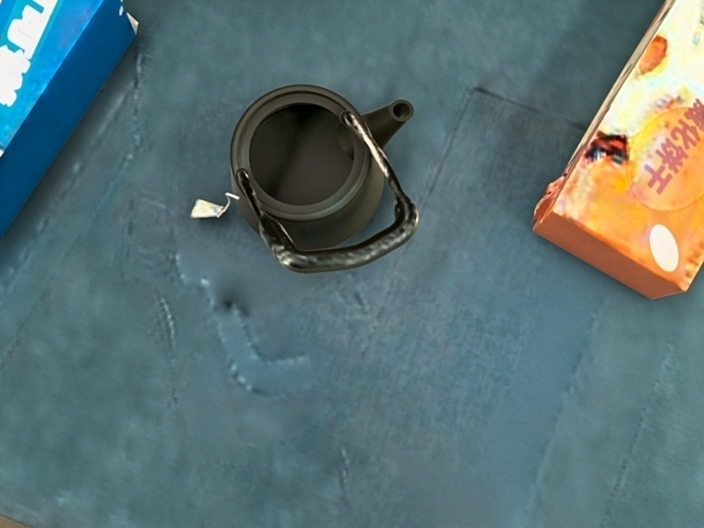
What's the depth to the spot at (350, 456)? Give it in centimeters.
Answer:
about 44.3 cm
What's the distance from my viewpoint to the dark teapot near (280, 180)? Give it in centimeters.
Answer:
about 46.1 cm
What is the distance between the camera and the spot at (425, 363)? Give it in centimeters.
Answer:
about 44.9 cm
